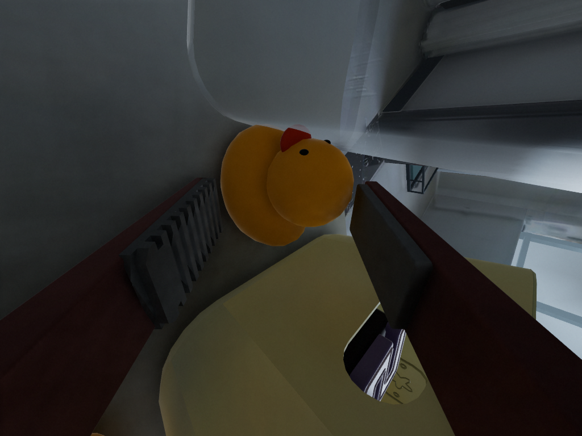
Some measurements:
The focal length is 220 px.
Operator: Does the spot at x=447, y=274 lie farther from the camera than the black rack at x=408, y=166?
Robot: no
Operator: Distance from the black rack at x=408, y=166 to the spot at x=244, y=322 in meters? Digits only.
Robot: 1.697
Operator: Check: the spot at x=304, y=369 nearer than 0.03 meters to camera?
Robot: no
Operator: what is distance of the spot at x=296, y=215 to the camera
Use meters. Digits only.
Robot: 0.070
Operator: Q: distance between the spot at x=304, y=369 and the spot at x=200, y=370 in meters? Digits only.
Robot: 0.037
